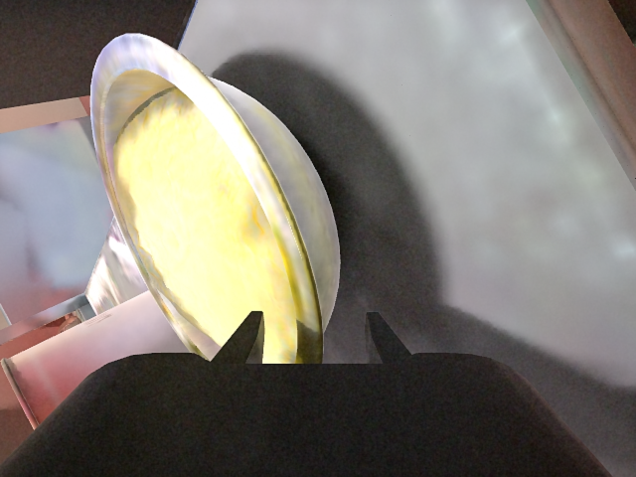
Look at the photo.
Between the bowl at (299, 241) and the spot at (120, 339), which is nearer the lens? That's the bowl at (299, 241).
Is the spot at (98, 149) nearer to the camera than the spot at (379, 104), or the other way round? Pretty sure it's the spot at (379, 104).
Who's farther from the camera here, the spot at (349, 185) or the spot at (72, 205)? The more distant is the spot at (72, 205).
